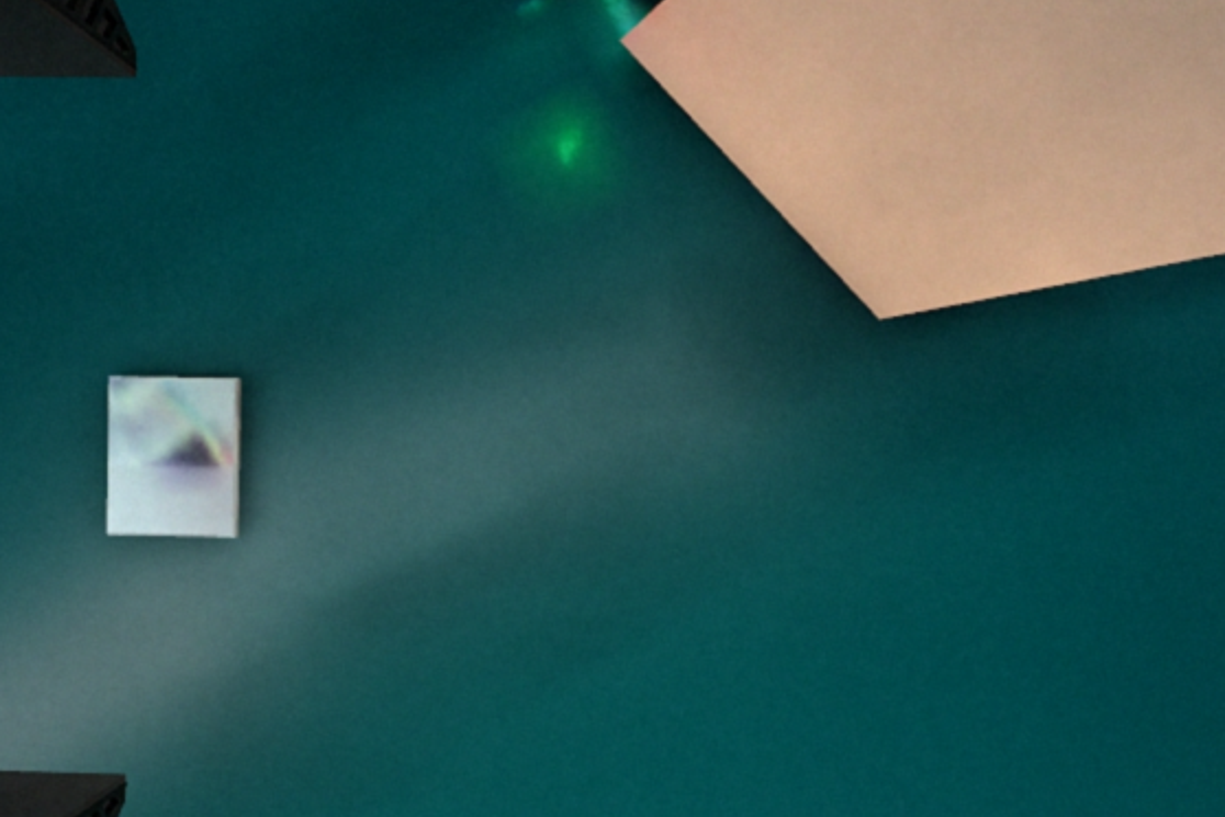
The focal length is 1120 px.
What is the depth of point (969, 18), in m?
0.16
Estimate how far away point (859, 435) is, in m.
0.24
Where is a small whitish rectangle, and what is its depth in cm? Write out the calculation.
Position in the image: (174, 457)
Opposite edges: (172, 535), (175, 378)
Apparent span = √((175 − 172)² + (535 − 378)²) = 157 px
Real span ≈ 3.4 cm
Distance from the camera = focal length × real span ÷ apparent span = 1120 × 3.4 ÷ 157 = 24.3 cm
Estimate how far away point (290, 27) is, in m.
0.24
